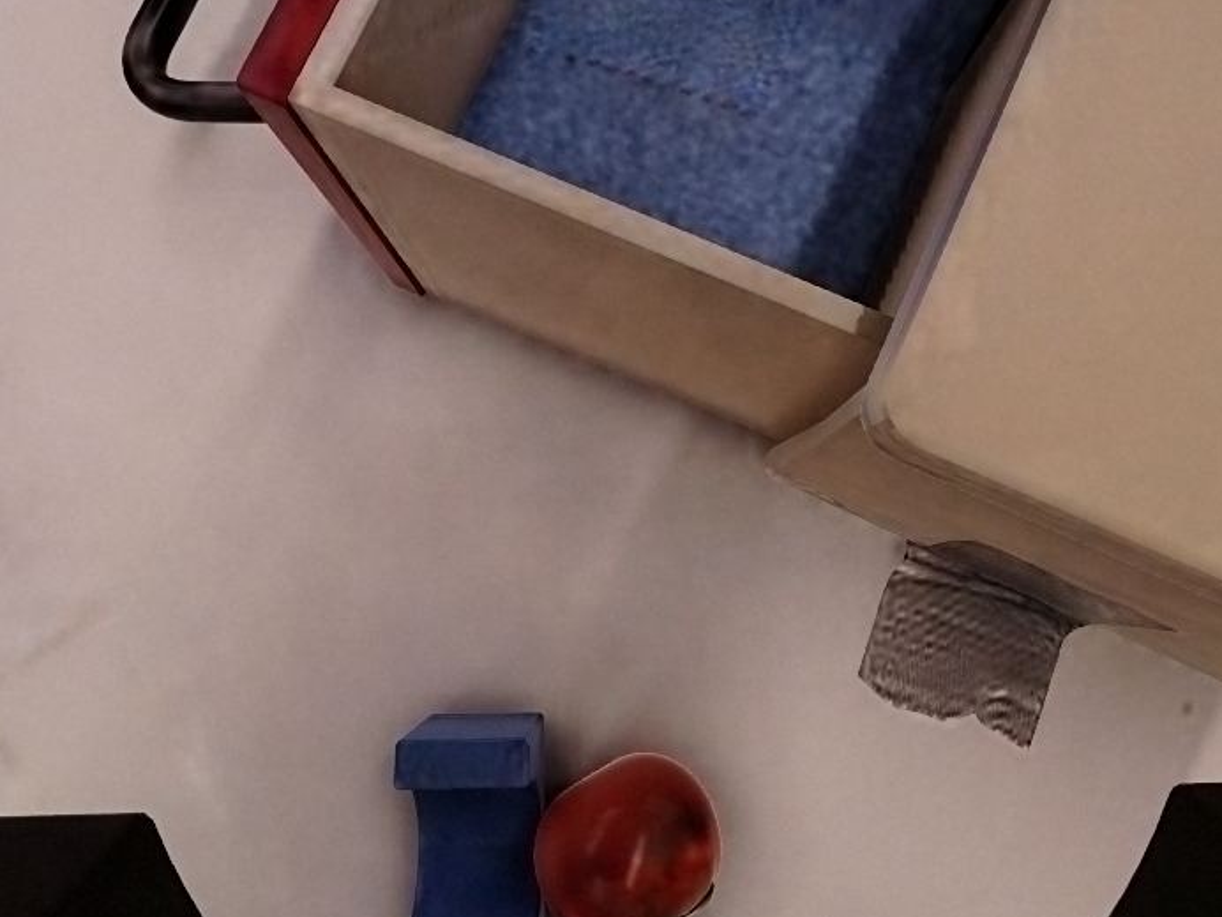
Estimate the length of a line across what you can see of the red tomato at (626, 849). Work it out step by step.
Actual size ≈ 4.1 cm
Edges: (533, 852), (721, 846)
Size in the image = √((721 - 533)² + (852 - 846)²) = 188 px
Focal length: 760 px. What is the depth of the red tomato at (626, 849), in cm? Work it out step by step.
Distance = focal length · actual size / size in the image = 760 · 4.1 / 188 = 16.6 cm
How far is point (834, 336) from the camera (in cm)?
12.3
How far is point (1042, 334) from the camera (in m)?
0.102
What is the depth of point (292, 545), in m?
0.201
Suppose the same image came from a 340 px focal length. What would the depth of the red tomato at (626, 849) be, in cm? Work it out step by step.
Distance = focal length · actual size / size in the image = 340 · 4.1 / 188 = 7.4 cm
